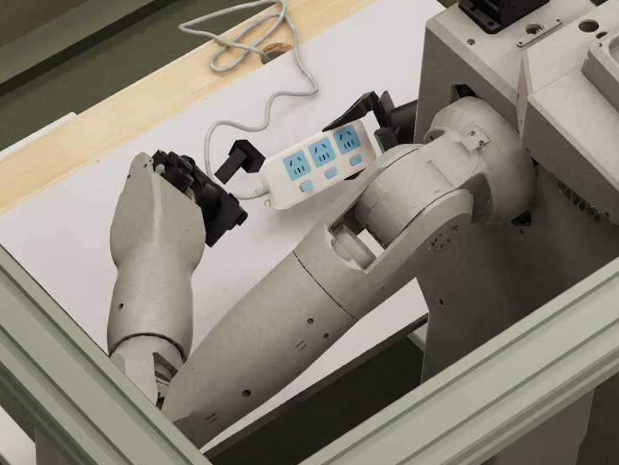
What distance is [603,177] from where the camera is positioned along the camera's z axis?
331.0 cm

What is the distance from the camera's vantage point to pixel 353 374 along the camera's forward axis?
491.1 cm

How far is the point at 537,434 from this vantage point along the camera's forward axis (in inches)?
156.59

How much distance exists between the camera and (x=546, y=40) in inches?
134.58

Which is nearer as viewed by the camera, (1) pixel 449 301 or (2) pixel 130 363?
(2) pixel 130 363

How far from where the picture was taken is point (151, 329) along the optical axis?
11.947 ft

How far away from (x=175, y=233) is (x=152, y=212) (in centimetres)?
3.9

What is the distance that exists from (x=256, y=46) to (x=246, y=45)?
3.9 centimetres

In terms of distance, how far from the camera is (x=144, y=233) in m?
3.761

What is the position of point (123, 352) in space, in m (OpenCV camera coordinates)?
(-0.224, 0.144, 3.609)

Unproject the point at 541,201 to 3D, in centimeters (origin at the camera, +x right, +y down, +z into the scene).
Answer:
(27.3, -3.7, 352.0)

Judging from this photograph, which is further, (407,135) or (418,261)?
(407,135)

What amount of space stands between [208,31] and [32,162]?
1123mm

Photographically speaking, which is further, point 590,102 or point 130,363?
point 130,363

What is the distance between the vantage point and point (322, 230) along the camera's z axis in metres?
3.483

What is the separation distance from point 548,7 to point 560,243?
28.2 centimetres

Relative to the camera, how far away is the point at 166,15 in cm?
541.3
